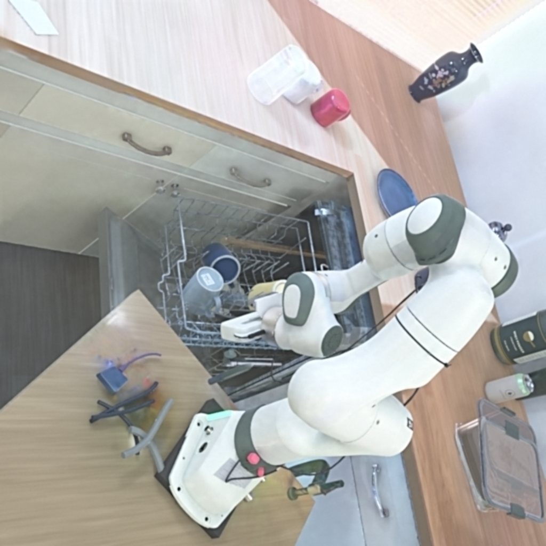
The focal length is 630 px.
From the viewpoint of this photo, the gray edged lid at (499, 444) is 1.6 metres away.
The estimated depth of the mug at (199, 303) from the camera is 1.6 metres.
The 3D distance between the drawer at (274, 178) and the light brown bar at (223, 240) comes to 0.2 metres.
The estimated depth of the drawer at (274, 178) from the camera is 1.8 metres.
